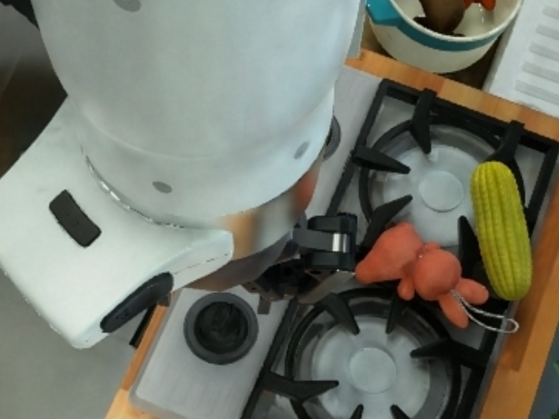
Find the true width of the yellow corn plushy located at (488, 182). -> 3.1 centimetres
Would the stove knob located at (230, 324) go between two walls 2 centimetres apart? Yes or no? -> no
Tell me how long the yellow corn plushy located at (488, 182) is, end to end. -> 9.2 centimetres
how far is the yellow corn plushy located at (488, 182) from the stove knob located at (230, 324) in real life -> 19.2 centimetres
